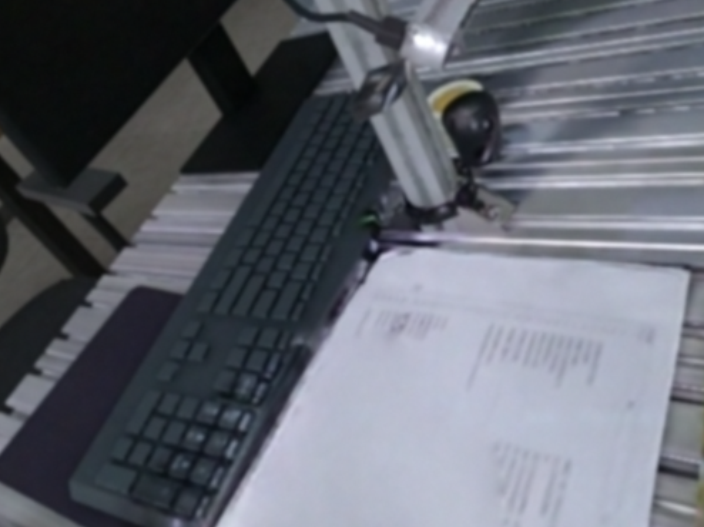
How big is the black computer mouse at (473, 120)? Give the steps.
Real span ≈ 6.0 cm
Edges: (460, 94), (493, 160)
Apparent span = sqrt((493 - 460)^2 + (160 - 94)^2) = 74 px
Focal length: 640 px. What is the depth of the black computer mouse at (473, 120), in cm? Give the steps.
Depth = focal length * real span / apparent span = 640 * 6.0 / 74 = 51.9 cm
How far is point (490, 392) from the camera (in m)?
0.369
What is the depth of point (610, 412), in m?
0.331
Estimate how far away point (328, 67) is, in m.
0.768
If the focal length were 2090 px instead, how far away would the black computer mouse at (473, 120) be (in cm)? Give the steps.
Depth = focal length * real span / apparent span = 2090 * 6.0 / 74 = 169.5 cm
